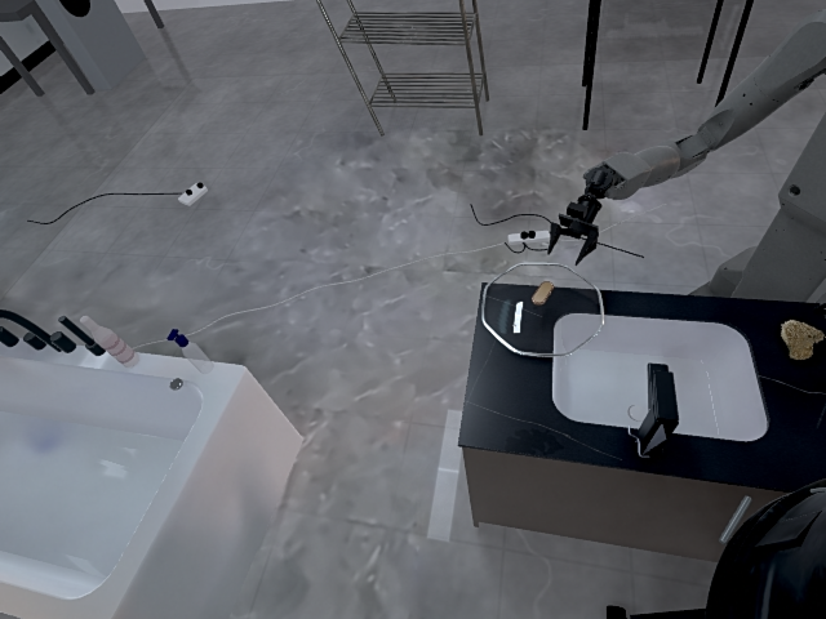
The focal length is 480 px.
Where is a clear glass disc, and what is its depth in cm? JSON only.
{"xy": [559, 314], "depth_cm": 121.5}
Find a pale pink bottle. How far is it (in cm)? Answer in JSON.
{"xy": [114, 347], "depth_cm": 150.9}
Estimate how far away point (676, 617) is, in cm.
109.6
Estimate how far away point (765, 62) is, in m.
1.177
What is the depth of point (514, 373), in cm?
117.6
